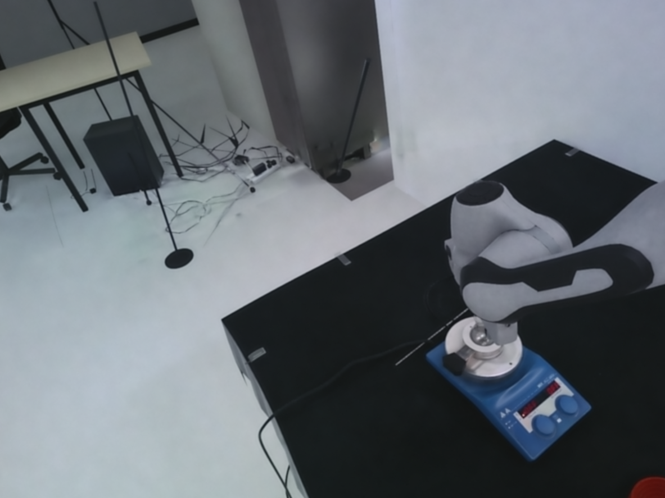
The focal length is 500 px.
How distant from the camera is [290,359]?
1.140 m

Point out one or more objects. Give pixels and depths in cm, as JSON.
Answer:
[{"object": "blue hotplate stirrer", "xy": [551, 407], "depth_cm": 90.4}, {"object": "silver metal heating block", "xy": [488, 358], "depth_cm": 93.6}]

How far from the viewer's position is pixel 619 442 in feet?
2.884

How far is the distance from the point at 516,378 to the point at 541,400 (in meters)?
0.056

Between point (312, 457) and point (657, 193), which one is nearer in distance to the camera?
point (657, 193)

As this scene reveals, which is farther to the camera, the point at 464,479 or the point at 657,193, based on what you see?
the point at 464,479

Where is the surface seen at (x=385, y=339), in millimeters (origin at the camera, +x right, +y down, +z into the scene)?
(120, 206, 1135)

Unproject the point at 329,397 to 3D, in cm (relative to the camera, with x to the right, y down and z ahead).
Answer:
(-0.7, 31.0, 104.8)

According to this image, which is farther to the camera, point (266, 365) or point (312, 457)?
point (266, 365)

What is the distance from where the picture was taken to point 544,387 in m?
0.925

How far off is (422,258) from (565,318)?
1.222 feet

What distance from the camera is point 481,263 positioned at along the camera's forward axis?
66.5 cm

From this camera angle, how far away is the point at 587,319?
1083mm

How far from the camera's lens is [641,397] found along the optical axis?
93.3 centimetres

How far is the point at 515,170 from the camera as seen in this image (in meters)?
1.535

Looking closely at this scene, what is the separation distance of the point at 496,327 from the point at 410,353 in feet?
1.084

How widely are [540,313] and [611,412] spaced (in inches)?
10.12

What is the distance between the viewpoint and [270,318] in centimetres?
124.6
